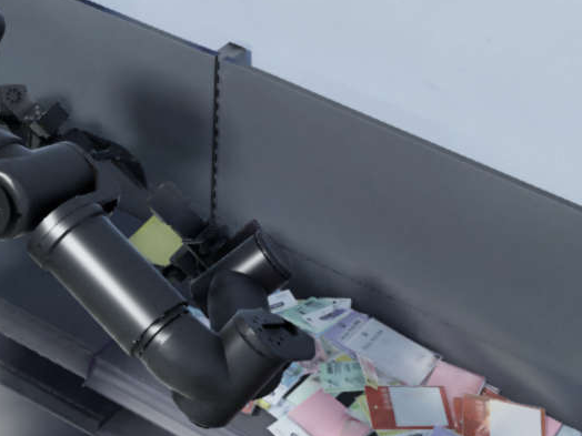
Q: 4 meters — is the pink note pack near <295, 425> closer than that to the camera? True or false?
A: True
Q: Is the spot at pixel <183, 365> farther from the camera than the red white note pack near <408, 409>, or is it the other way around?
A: red white note pack near <408, 409>
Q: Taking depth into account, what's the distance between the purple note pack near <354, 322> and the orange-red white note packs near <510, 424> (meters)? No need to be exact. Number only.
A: 0.3
